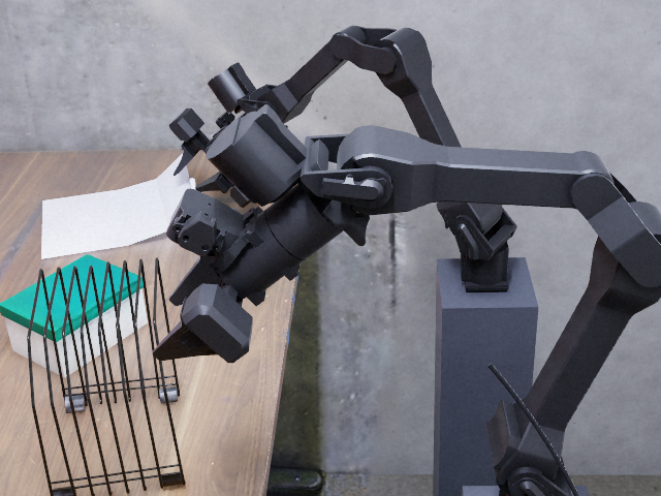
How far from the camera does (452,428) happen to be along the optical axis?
1.52 m

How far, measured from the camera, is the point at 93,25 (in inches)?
71.49

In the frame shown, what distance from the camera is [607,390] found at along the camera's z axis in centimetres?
217.6

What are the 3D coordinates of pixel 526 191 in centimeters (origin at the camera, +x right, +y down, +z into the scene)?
(16.4, -4.7, 80.3)

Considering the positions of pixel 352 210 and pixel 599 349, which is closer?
pixel 352 210

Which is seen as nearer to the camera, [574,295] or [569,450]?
[574,295]

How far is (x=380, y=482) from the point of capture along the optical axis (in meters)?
2.31

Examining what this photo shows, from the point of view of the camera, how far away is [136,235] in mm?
1618

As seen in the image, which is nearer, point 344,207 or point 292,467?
point 344,207

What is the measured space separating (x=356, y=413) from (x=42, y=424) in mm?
1123

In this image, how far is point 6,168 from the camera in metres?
1.88

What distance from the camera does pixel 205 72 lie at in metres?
1.85

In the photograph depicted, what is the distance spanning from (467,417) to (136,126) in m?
0.89

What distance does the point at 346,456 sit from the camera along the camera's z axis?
7.576ft

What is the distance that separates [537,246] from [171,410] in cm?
102.3

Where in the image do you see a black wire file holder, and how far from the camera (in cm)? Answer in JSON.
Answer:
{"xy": [82, 398], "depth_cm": 123.1}

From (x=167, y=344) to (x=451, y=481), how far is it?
863 mm

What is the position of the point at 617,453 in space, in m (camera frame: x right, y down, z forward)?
(0.677, 0.484, 2.265)
